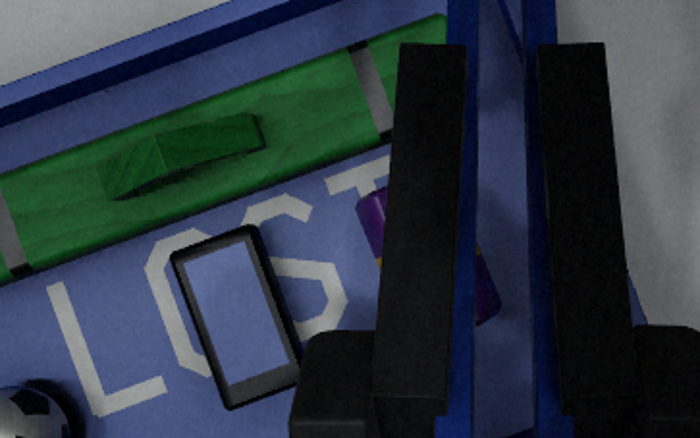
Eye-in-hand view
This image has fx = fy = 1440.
Would you say the case located at (108, 178) lies more than 20 centimetres from where the camera is?

yes

What is the depth value of the phone located at (236, 311)? Roughly is fine. Say it as you would aloud.

twenty-nine centimetres

What's the distance from my viewpoint to point (554, 390)? Roughly is fine. Say it as you would aloud.

sixteen centimetres

What is the distance between the camera and point (303, 112)? Roughly is fine. Say it as you would aloud.

twenty-eight centimetres

So is point (265, 379) further from the camera than 10 centimetres, would you say?

yes

What's the depth to point (565, 267)? Roughly is fine. Say it as you would aloud.

sixteen centimetres

the camera and point (270, 236) less than 50 centimetres apart?

yes

The phone located at (236, 311) to the case located at (108, 178), how far? Roughly is fine. Say it as you would aloud.

four centimetres

